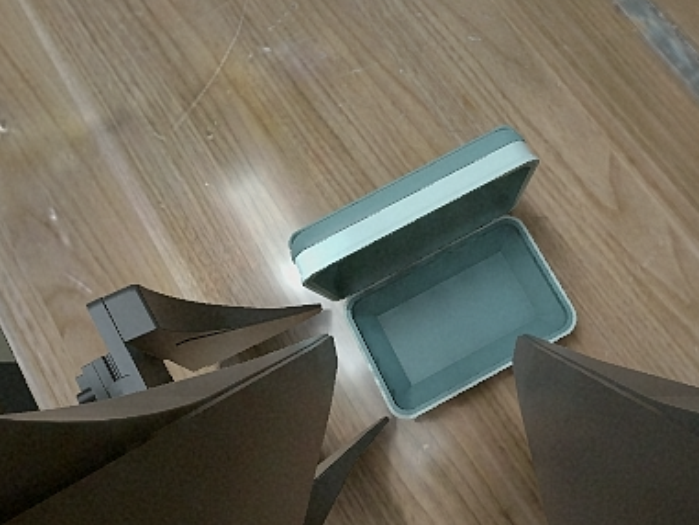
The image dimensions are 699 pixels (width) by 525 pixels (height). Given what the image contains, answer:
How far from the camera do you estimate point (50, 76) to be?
1.208 ft

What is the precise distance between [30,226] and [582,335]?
1.193 feet

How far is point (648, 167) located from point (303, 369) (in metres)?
0.28

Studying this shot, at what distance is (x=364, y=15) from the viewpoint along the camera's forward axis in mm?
331

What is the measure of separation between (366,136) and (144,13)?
0.19 metres

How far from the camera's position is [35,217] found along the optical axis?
345 mm

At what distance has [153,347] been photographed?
0.650 feet

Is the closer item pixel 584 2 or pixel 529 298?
pixel 529 298

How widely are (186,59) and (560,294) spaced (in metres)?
0.30

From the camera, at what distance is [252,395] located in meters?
0.07

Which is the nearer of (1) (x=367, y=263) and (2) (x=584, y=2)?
(1) (x=367, y=263)

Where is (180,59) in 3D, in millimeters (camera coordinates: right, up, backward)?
(-113, 141, -351)

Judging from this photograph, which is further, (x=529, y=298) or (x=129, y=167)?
(x=129, y=167)

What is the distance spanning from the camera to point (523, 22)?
30.6 cm

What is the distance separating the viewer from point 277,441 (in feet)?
0.26

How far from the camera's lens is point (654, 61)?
281mm

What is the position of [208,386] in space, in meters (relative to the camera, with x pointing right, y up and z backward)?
(-0.018, -0.016, -0.064)

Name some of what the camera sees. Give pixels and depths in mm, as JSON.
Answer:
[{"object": "teal case", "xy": [415, 267], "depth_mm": 262}]
